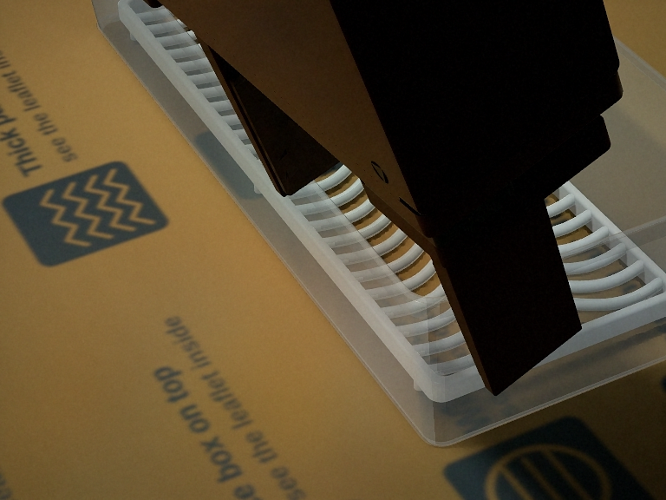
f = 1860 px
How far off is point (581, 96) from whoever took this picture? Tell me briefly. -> 12.0 inches.
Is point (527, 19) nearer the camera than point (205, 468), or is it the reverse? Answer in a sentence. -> Pretty sure it's point (527, 19).
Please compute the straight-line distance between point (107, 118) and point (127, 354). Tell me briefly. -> Estimated: 5.0 inches.
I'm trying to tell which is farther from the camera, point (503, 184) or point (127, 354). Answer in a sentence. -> My answer is point (127, 354).
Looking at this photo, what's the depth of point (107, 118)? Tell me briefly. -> Close to 26.1 inches.
